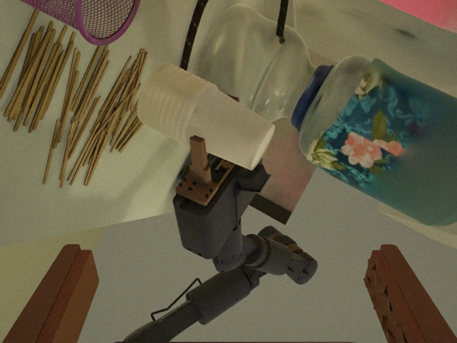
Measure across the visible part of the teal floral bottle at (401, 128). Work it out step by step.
Actual span ~ 25.6 cm
Edges: (368, 195), (424, 83)
Apparent span = sqrt((424 - 368)**2 + (195 - 83)**2) = 125 px
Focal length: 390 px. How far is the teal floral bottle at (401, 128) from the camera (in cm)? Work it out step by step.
Depth = focal length * actual span / apparent span = 390 * 25.6 / 125 = 79.9 cm
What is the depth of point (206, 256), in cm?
45.9
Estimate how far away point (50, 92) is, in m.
0.487
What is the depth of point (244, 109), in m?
0.374
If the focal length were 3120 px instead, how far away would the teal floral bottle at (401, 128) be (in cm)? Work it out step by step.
Depth = focal length * actual span / apparent span = 3120 * 25.6 / 125 = 639.0 cm
